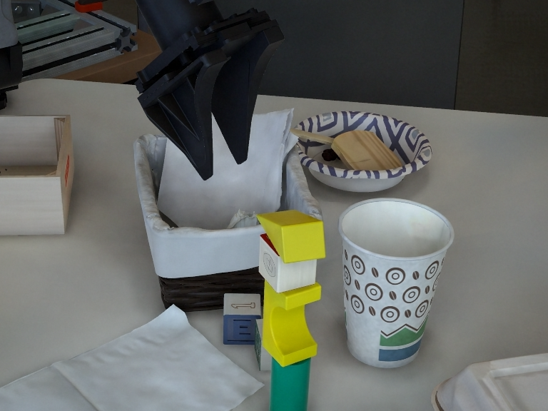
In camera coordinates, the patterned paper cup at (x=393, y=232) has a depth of 871 millimetres.
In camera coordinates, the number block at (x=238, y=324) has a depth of 864 millimetres.
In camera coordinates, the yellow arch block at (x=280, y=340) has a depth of 758 millimetres.
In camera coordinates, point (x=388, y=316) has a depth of 823 millimetres.
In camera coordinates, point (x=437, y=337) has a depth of 893 millimetres.
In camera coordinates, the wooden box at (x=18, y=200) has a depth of 987 millimetres.
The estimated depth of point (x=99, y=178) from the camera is 1107 millimetres.
